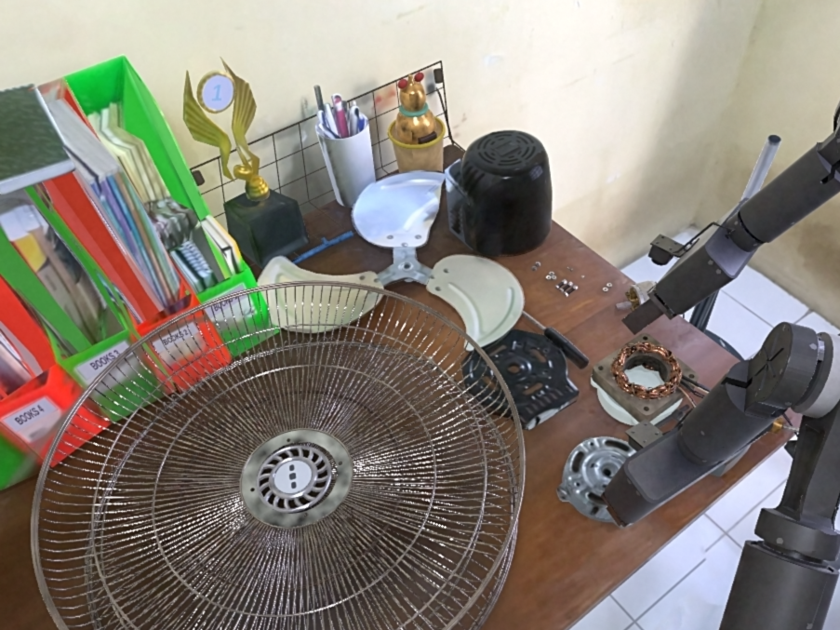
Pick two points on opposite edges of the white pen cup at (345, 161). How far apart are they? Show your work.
Real size: about 7.3 cm
Edges: (326, 165), (372, 156)
Apparent size = sqrt((372 - 326)^2 + (165 - 156)^2) = 47 px
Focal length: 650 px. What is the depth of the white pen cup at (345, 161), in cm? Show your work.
Distance = focal length * real size / apparent size = 650 * 7.3 / 47 = 101.0 cm
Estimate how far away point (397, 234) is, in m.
1.007
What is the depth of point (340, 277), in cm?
95.1
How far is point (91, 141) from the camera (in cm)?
69.2
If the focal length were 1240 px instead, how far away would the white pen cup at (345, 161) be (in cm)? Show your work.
Distance = focal length * real size / apparent size = 1240 * 7.3 / 47 = 192.6 cm
